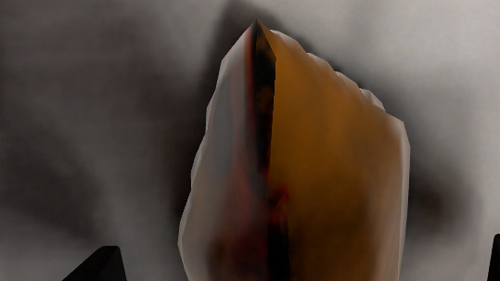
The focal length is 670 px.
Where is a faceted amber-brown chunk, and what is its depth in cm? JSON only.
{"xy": [328, 229], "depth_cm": 8.3}
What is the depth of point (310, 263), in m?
0.082
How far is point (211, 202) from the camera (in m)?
0.095
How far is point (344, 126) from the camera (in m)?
0.089
